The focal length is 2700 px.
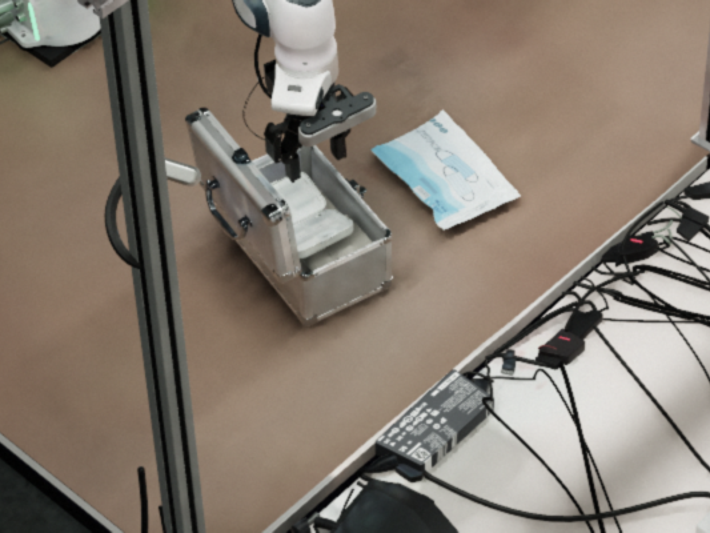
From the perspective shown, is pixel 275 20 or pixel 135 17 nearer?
pixel 135 17

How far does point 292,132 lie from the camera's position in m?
3.912

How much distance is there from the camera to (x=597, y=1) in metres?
4.584

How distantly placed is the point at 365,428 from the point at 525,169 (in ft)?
1.920

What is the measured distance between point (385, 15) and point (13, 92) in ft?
2.098

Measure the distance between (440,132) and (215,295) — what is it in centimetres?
47.9

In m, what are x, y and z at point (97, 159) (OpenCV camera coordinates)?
(-0.414, -0.173, 4.355)

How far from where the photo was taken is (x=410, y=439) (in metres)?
3.941

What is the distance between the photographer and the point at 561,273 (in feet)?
13.676

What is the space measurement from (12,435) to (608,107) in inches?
44.72

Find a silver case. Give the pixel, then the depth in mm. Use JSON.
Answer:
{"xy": [255, 223], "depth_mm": 3959}

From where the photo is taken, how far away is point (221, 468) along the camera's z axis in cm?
393.3

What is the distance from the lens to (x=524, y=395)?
13.226 ft

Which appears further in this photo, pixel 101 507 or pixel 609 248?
pixel 609 248

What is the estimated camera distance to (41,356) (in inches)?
160.64

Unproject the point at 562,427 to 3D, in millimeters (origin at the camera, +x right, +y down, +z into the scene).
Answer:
(307, 237, 3990)

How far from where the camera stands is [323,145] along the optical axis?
171.92 inches

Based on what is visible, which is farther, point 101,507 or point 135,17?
point 101,507
